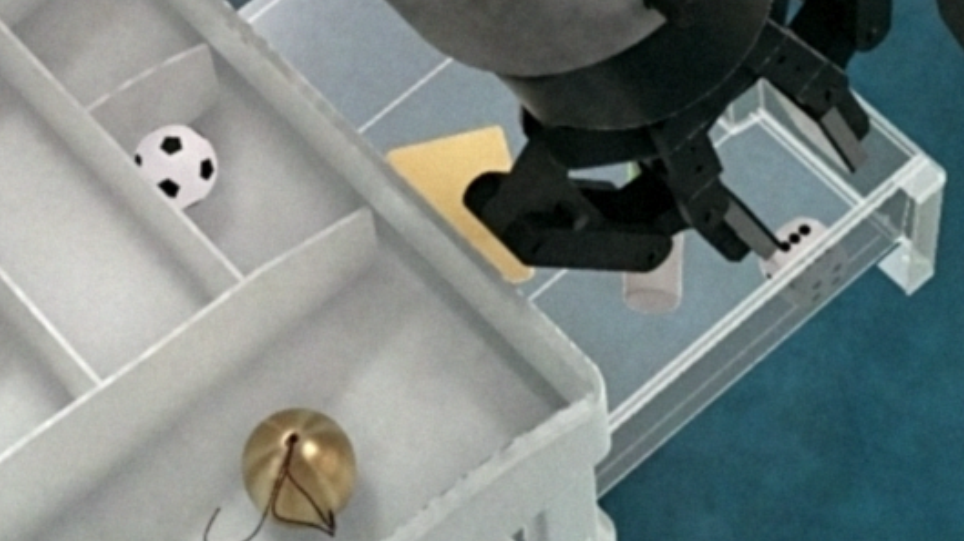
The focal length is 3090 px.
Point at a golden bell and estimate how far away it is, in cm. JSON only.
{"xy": [297, 479], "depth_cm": 76.1}
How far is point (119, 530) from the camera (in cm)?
78.7
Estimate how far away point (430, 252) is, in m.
0.807
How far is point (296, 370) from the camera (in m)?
0.803
